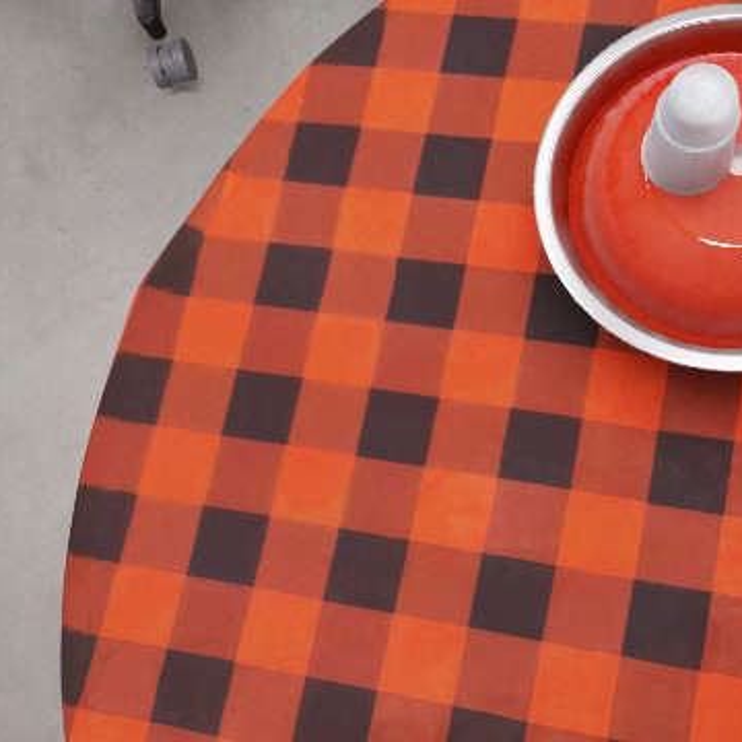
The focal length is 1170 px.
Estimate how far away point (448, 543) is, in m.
0.635
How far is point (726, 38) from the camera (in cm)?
61.7
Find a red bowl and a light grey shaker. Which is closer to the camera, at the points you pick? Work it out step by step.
Red bowl: pixel (625, 229), depth ≈ 57.4 cm
Light grey shaker: pixel (707, 104), depth ≈ 48.9 cm
Comparison: 48.9 < 57.4
Answer: light grey shaker
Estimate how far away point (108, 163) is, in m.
1.606
